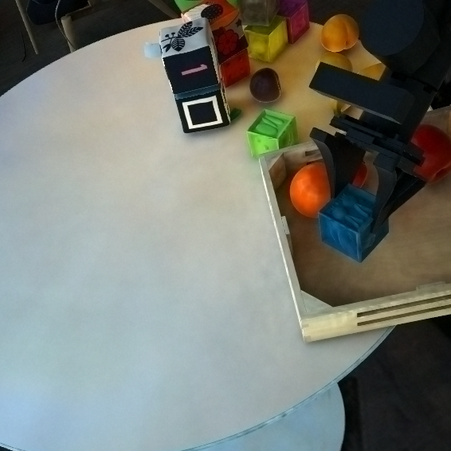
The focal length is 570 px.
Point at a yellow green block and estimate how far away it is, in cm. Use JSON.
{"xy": [275, 35], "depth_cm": 101.0}
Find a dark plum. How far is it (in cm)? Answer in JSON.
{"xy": [265, 83], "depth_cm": 93.0}
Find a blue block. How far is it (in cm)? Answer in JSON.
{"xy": [339, 213], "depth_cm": 63.5}
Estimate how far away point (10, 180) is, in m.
1.027
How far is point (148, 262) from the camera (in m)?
0.831
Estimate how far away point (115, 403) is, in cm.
71.1
